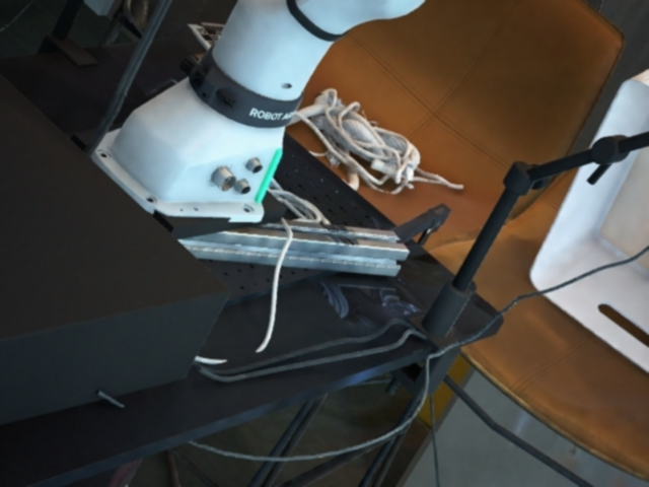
**Question:** Can you tell how far the long white cord near 340,130 is from the camera?
**Answer:** 11.3 feet

**Question:** Quick sanity check: the spot at 2,428 more than 11 feet out from the camera?
**Answer:** No

**Question:** How far is the spot at 307,48 from me, looking through this camera?
**Answer:** 8.9 feet

**Question:** what depth is the spot at 183,240 at
**Answer:** 9.1 feet

**Question:** distance the long white cord near 340,130 and the spot at 2,428
**Answer:** 3.9 feet

**Question:** Give the depth of the spot at 68,235 relative to the camera.
**Answer:** 8.1 feet

